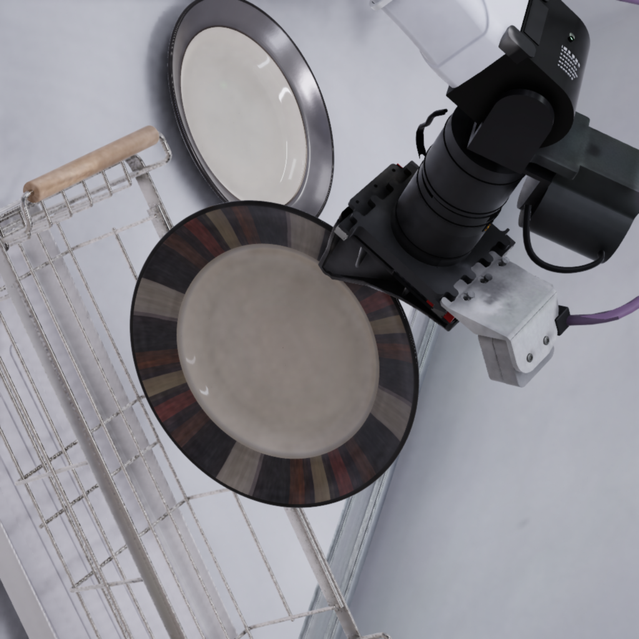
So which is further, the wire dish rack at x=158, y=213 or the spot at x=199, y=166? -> I'd go with the spot at x=199, y=166.
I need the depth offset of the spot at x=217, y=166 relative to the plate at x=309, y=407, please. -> It's 35 centimeters deeper.
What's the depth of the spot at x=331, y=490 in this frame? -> About 141 centimeters.
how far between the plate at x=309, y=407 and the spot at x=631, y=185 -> I'd say 34 centimeters.
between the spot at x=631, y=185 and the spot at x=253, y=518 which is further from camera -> The spot at x=253, y=518 sits farther back.
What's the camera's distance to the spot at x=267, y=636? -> That's 167 centimeters.
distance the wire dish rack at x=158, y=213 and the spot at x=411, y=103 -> Roughly 68 centimeters.
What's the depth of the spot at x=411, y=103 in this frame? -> I'd estimate 208 centimeters.
